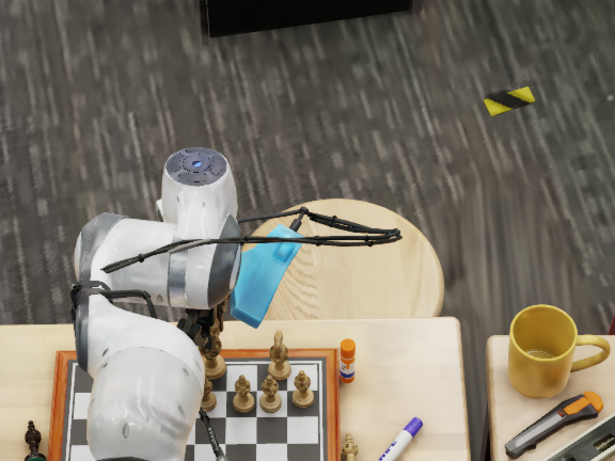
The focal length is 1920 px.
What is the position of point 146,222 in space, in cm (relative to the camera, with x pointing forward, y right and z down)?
(215.8, -18.1, -0.9)

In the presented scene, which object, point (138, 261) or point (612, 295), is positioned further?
point (612, 295)

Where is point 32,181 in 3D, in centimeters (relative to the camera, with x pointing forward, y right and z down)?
(398.4, -57.2, -10.1)

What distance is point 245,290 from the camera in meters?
2.265

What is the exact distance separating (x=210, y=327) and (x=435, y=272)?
2.339 ft

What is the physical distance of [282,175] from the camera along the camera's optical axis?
3.989m

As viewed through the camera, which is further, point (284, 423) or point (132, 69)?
point (132, 69)

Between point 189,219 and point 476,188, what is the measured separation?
1891 millimetres

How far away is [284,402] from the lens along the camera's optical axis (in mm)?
2494

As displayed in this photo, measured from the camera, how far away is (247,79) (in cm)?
414.0

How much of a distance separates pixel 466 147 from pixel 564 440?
1.609 m

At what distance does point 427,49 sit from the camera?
13.722 ft

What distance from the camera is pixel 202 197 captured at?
7.031 feet

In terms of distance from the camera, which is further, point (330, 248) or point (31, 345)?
point (330, 248)

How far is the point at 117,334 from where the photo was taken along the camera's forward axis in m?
1.958

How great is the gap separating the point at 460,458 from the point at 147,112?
1.793 metres

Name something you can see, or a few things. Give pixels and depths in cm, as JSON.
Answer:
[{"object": "cream knight", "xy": [274, 368], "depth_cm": 250.9}, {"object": "yellow mug", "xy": [545, 352], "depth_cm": 255.5}]

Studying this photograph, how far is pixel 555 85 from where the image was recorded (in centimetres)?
412.3
